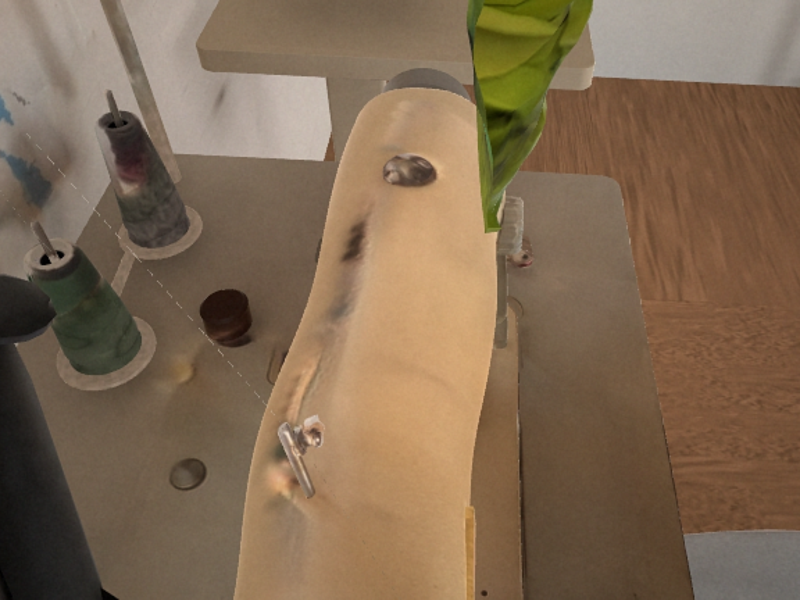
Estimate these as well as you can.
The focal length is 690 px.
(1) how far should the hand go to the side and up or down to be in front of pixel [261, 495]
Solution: Left: 0.08 m, then down: 0.15 m
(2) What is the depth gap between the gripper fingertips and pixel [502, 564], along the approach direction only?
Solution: Roughly 0.24 m
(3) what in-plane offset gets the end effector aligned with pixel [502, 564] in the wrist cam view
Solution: Right: 0.03 m, then down: 0.33 m
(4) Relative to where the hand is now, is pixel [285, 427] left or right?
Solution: Left
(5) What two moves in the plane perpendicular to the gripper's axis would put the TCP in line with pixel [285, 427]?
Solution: Left: 0.06 m, then down: 0.09 m
